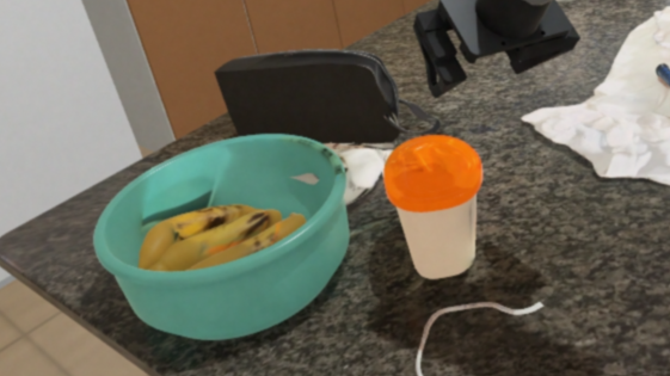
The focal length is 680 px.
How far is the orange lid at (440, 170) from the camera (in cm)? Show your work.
Physical span ≈ 9.9 cm
Opposite edges: (384, 180), (482, 164)
Apparent span = sqrt((482 - 384)^2 + (180 - 164)^2) = 99 px
Distance = focal length * physical span / apparent span = 680 * 9.9 / 99 = 68.0 cm
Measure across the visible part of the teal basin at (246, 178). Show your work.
Physical span ≈ 22.1 cm
Opposite edges: (115, 277), (345, 200)
Apparent span = sqrt((345 - 115)^2 + (277 - 200)^2) = 243 px
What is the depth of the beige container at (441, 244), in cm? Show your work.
Physical span ≈ 6.9 cm
Opposite edges: (407, 244), (475, 233)
Apparent span = sqrt((475 - 407)^2 + (244 - 233)^2) = 69 px
Distance = focal length * physical span / apparent span = 680 * 6.9 / 69 = 68.0 cm
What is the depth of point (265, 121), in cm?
95.7
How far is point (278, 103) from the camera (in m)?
0.936
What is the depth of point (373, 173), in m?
0.831
